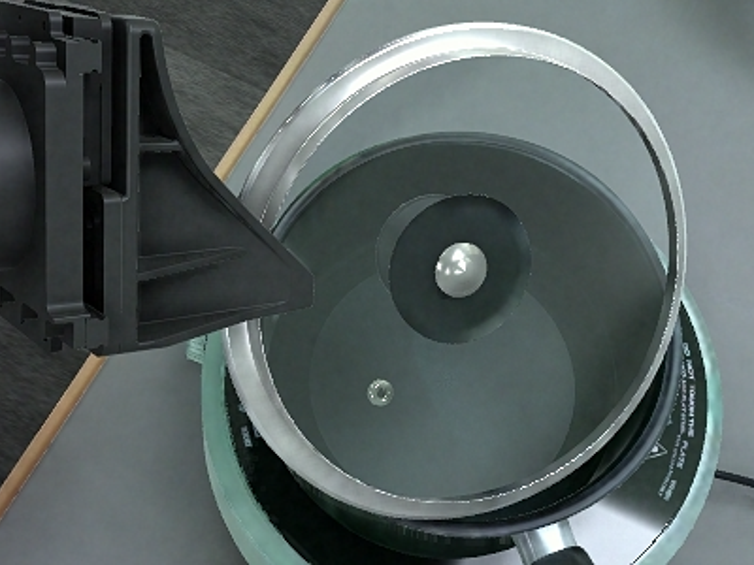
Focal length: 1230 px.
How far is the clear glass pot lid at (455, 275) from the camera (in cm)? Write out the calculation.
Actual span: about 19.3 cm
Edge pixels: (425, 519), (488, 22)
Span in pixels = sqrt((488 - 425)^2 + (519 - 22)^2) = 501 px
Depth = focal length * actual span / span in pixels = 1230 * 19.3 / 501 = 47.4 cm
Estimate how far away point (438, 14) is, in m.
0.805
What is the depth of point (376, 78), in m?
0.438
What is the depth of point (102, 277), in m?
0.360
